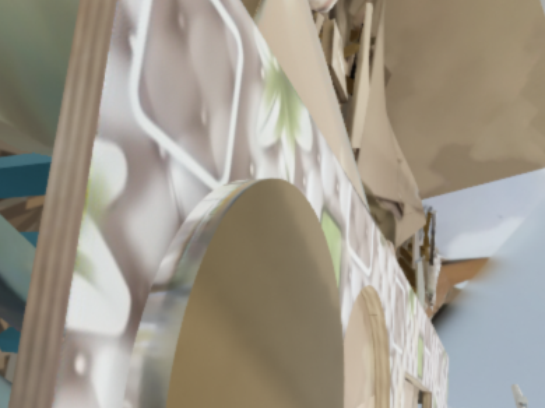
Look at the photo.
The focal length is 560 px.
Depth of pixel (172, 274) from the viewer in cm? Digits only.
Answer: 21.1
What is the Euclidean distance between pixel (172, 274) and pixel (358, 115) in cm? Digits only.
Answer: 131.3
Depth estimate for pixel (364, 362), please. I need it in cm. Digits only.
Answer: 64.4
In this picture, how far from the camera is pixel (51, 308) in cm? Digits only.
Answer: 16.8
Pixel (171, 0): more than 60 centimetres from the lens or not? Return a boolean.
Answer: false
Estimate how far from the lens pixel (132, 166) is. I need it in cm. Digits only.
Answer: 20.3
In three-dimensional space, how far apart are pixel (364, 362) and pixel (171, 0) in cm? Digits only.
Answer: 50.8
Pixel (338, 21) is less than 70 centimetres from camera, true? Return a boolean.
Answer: false
